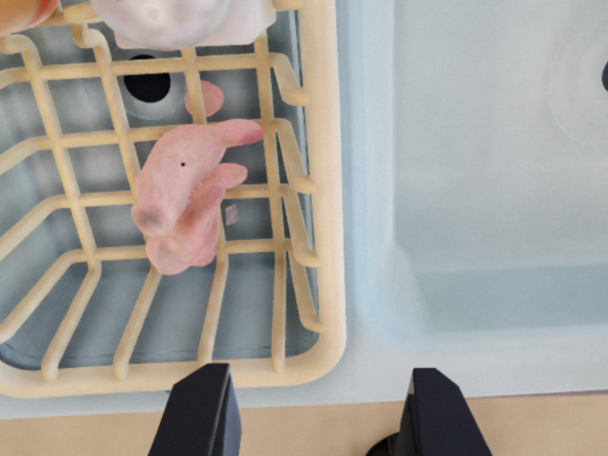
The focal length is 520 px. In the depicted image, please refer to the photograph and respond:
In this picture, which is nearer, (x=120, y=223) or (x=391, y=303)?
(x=391, y=303)

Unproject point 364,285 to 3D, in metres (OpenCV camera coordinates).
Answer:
(0.020, 0.019, 0.175)

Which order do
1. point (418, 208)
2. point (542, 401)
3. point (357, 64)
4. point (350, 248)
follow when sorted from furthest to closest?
point (542, 401), point (418, 208), point (350, 248), point (357, 64)

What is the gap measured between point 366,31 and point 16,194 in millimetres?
147

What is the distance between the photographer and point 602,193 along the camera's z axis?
0.714 feet

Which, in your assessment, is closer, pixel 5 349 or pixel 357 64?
pixel 357 64

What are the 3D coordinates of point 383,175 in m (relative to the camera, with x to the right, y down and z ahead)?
(0.029, -0.019, 0.191)

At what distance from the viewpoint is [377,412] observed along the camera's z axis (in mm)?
366

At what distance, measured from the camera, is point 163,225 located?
0.561ft

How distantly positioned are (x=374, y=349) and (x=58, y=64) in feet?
0.503

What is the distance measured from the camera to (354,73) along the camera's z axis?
0.139 metres

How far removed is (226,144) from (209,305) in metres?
0.063

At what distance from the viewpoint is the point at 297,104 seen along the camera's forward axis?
0.135 metres

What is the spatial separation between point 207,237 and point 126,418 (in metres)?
0.231

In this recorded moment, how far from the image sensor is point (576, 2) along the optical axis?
181mm

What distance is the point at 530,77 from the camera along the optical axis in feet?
0.635

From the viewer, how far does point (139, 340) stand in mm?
198
